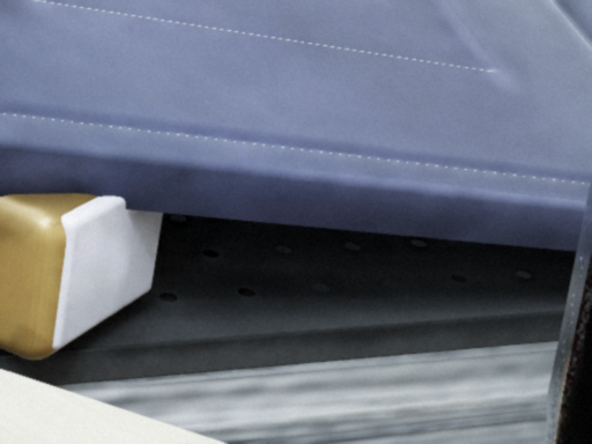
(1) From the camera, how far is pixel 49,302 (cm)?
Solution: 43.0
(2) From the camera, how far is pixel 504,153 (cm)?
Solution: 53.8
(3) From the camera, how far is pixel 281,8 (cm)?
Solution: 56.9
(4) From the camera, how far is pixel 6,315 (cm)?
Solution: 43.4
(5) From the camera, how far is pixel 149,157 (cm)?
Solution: 44.1
